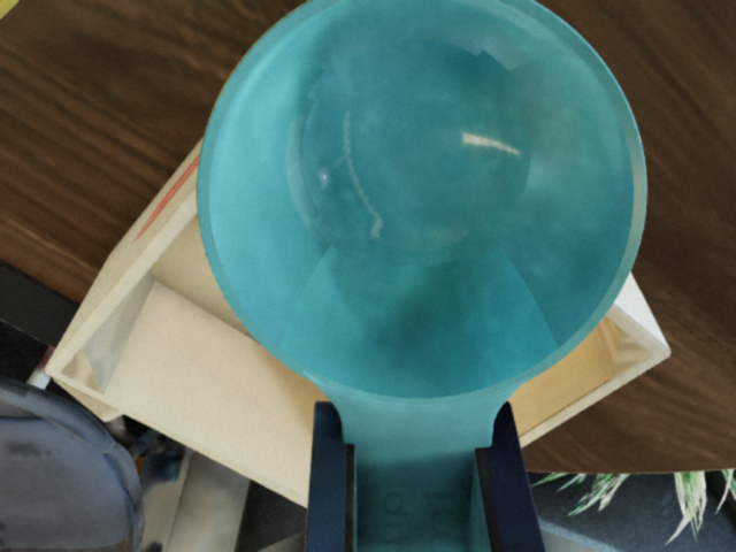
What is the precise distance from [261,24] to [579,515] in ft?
3.860

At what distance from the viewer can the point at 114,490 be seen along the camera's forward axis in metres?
1.398

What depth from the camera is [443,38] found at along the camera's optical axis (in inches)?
4.29

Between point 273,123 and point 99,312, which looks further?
point 99,312

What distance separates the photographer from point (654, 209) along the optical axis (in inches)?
9.26

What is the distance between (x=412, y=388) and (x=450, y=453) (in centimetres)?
1.2

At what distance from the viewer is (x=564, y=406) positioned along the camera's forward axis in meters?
0.208

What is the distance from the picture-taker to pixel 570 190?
0.359ft

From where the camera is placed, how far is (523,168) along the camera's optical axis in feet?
0.386

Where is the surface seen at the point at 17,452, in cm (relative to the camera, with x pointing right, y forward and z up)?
(-69.2, 132.7, -34.9)

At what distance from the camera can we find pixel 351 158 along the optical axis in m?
0.122

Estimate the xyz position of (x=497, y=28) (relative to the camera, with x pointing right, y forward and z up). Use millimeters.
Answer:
(19, 101, 37)

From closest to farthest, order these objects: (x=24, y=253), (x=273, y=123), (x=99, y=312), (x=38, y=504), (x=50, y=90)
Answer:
(x=273, y=123)
(x=99, y=312)
(x=50, y=90)
(x=24, y=253)
(x=38, y=504)

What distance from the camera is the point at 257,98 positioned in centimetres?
9.9

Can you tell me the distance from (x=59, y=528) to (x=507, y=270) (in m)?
1.627

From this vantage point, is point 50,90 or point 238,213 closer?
point 238,213

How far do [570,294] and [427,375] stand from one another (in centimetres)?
2.5
